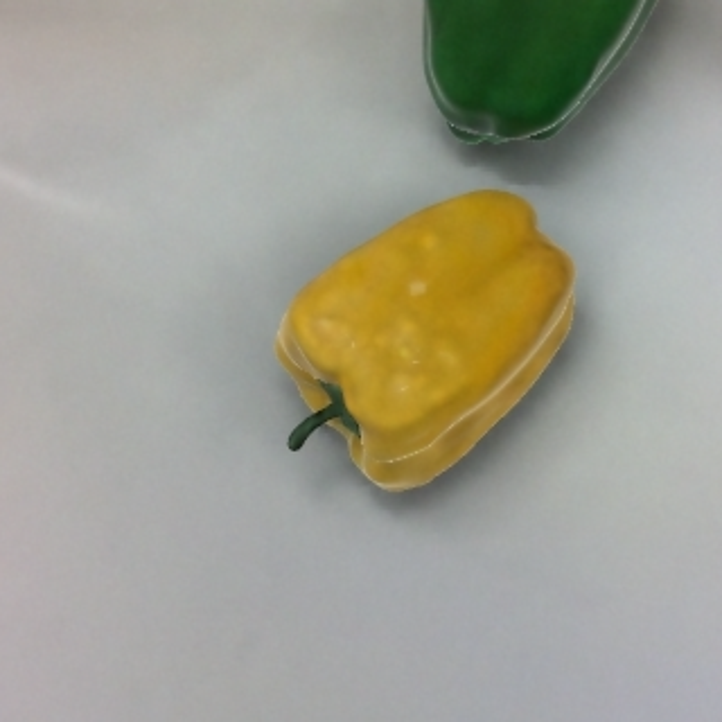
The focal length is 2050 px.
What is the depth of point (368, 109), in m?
0.67
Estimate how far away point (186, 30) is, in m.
0.69
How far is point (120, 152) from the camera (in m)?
0.69
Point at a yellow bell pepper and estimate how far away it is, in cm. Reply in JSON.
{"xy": [447, 330], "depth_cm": 59.7}
